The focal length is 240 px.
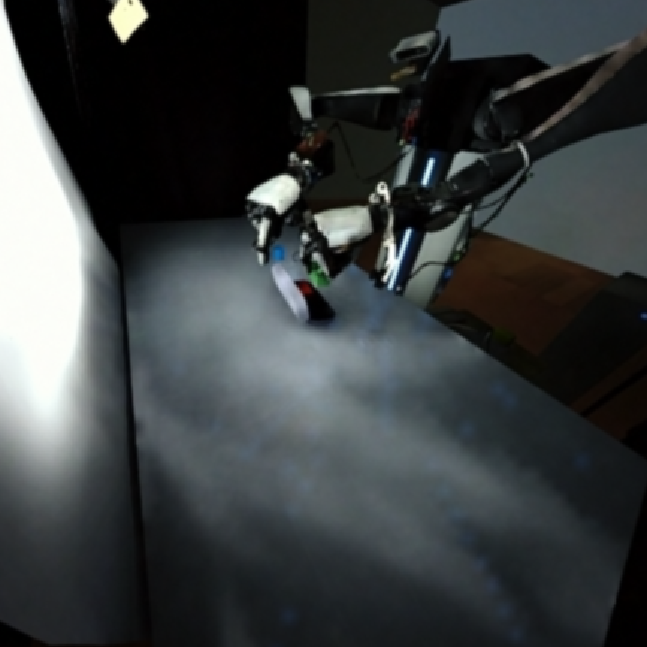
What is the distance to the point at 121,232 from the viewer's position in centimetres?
73.3

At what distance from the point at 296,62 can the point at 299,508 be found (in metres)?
1.531

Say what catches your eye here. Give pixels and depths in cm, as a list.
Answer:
- grey purple case (320, 308): 56.0 cm

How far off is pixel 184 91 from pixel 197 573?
1.245m

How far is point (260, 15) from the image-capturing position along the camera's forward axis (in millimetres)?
818

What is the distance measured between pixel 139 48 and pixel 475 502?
133.2cm

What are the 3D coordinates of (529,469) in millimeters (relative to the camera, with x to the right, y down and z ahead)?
(273, 191, 352)

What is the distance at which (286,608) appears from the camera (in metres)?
0.226

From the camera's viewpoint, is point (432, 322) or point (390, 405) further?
point (432, 322)

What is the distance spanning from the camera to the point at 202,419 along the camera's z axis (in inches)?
13.18

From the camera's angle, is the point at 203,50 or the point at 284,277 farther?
the point at 203,50

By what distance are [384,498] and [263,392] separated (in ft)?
0.672

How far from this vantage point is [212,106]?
87.0 centimetres

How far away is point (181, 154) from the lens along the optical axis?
881 mm

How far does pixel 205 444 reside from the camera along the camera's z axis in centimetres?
31.2

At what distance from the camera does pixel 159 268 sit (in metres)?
0.604

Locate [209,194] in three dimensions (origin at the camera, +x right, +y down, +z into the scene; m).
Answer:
(-0.510, -0.581, 1.029)

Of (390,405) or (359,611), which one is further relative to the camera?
(390,405)
